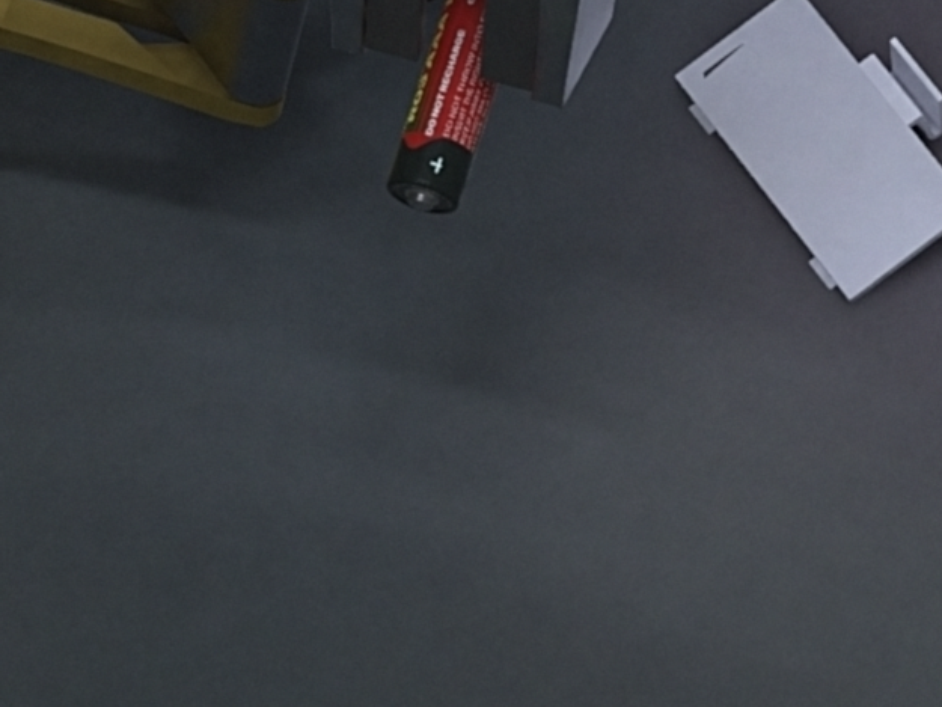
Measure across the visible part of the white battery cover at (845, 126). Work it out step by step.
Real span ≈ 3.0 cm
Opposite edges: (764, 190), (920, 68)
Apparent span = √((920 - 764)² + (190 - 68)²) = 198 px
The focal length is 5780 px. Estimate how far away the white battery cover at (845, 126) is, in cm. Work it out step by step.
Distance = focal length · real span / apparent span = 5780 · 3.0 / 198 = 87.6 cm
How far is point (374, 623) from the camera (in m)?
0.842
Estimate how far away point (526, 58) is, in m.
0.774
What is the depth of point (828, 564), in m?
0.844
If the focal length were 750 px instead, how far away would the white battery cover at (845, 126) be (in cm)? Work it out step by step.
Distance = focal length · real span / apparent span = 750 · 3.0 / 198 = 11.4 cm
